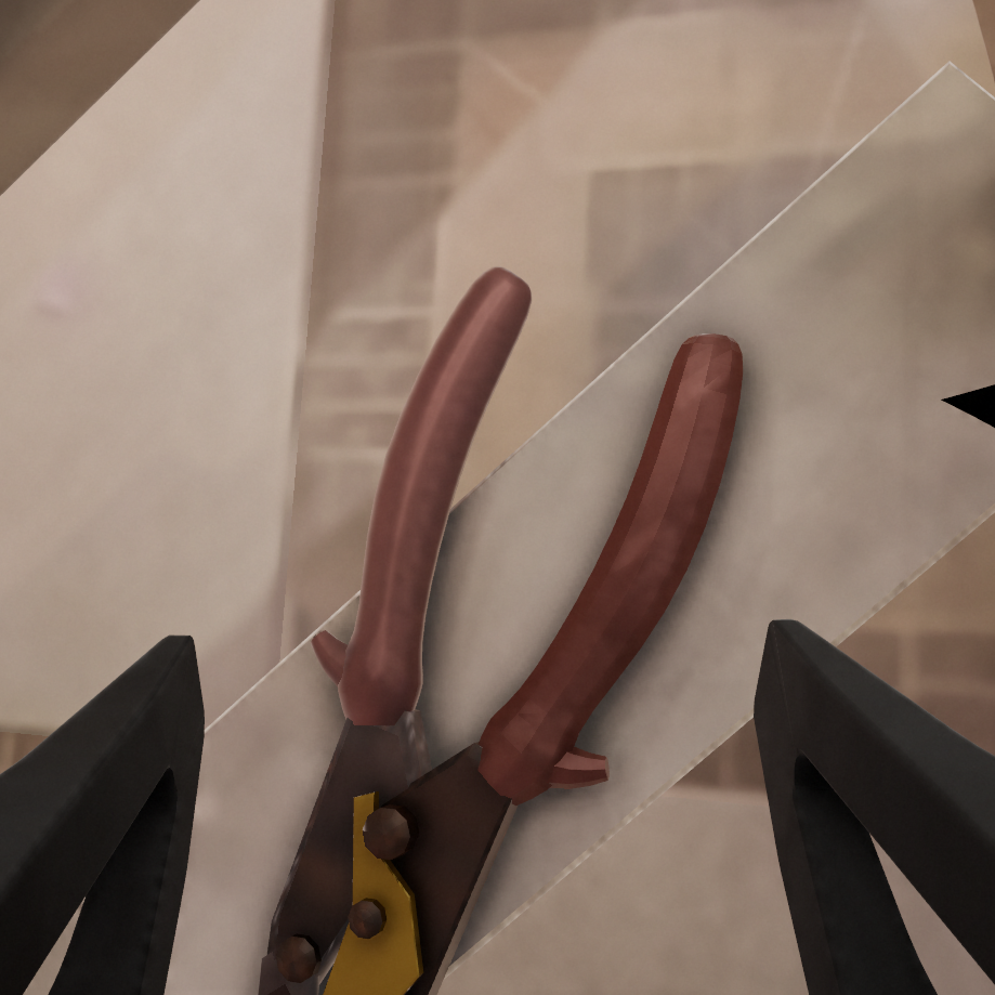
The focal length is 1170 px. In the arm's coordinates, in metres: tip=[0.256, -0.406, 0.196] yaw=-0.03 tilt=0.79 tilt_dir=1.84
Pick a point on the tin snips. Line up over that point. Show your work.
Tin snips: pixel (377, 865)
Spot straight below the gripper: (640, 674)
Offset right in the picture ≈ -0.056 m
Offset up in the picture ≈ -0.040 m
Picture right, in the arm's axes = (cos(yaw), sin(yaw)) = (cos(-0.03), sin(-0.03)) = (1.000, -0.030)
Picture up, in the arm's axes = (-sin(yaw), cos(yaw)) = (0.030, 1.000)
Move = offset right · picture right + offset up · picture up = -0.056 · (1.000, -0.030) + (-0.040) · (0.030, 1.000) = (-0.057, -0.038) m
New position = tip + move = (0.256, -0.406) + (-0.057, -0.038) = (0.199, -0.444) m
Distance to move = √((-0.057)² + (-0.038)²) = 0.069 m
Lined up before moving (within 0.02 m)? 0.069 ≥ 0.02, so no
